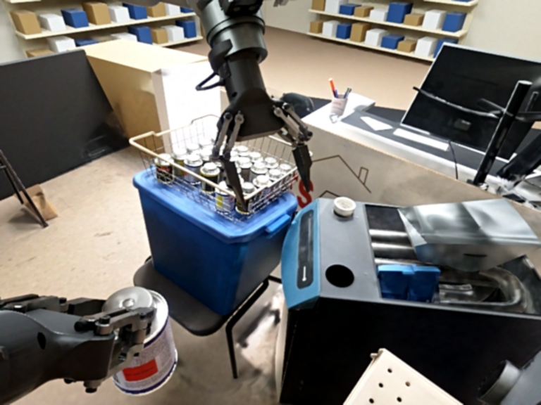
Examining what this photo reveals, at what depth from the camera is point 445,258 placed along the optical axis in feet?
3.316

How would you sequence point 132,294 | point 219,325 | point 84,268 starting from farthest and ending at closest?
point 84,268 → point 219,325 → point 132,294

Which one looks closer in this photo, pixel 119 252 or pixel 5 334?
pixel 5 334

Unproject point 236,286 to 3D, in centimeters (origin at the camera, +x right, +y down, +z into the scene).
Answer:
(-12.3, 30.3, 119.2)

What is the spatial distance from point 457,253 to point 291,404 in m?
0.974

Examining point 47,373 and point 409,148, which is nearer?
point 47,373

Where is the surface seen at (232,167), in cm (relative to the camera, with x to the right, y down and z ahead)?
(-4.5, -4.1, 38.5)

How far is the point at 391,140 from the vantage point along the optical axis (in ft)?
5.538

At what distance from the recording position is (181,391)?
1468mm

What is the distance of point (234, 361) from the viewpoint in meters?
1.426

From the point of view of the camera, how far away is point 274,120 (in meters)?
0.409

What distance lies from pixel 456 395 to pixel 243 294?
875 millimetres

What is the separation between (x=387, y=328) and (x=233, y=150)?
0.874 meters

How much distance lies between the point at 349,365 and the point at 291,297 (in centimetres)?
39.1

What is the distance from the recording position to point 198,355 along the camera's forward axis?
1598mm

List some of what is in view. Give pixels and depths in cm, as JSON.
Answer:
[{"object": "grey angular cover", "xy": [455, 235], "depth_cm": 99.6}, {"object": "wire basket", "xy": [222, 190], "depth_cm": 99.1}, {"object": "white pipe fitting", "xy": [339, 205], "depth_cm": 123.9}]

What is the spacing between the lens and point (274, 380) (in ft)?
4.979

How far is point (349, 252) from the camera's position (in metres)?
1.076
